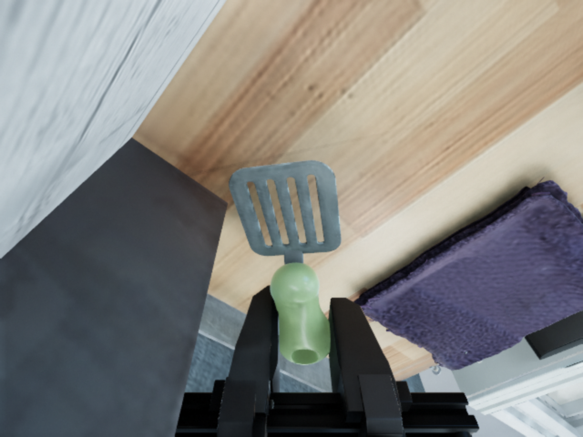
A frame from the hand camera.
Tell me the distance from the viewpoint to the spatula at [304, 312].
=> 4 inches
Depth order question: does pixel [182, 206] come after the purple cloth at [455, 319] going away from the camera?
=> no
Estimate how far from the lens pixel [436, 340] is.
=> 7 inches
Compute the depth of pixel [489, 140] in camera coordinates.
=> 5 inches
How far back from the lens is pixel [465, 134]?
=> 5 inches
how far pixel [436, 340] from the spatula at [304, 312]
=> 5 inches
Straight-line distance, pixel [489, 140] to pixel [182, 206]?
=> 5 inches
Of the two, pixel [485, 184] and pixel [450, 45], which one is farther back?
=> pixel [485, 184]
